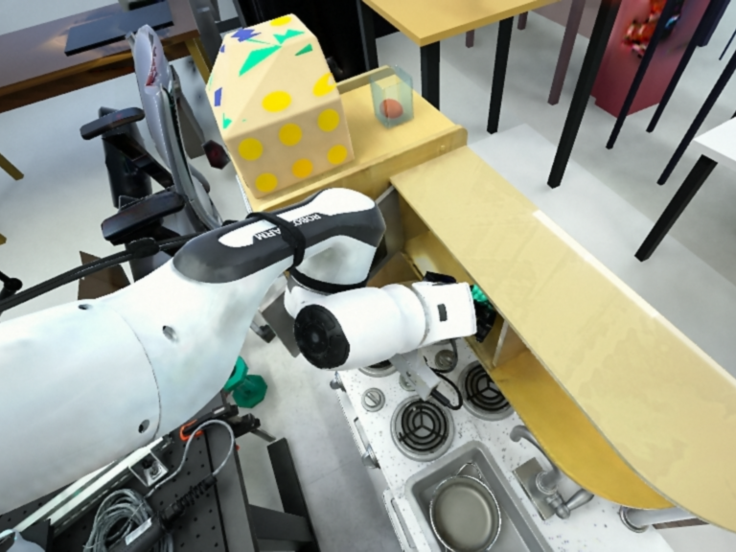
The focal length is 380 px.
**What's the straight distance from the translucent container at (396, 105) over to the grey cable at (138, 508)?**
79.5 cm

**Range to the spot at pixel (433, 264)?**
73.9 cm

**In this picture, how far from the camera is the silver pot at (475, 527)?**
73.2 cm

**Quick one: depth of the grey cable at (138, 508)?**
62.4 cm

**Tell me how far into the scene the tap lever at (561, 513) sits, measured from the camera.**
63.1 cm

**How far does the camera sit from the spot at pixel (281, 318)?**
57.4 cm

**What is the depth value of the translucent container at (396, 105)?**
65.8 cm

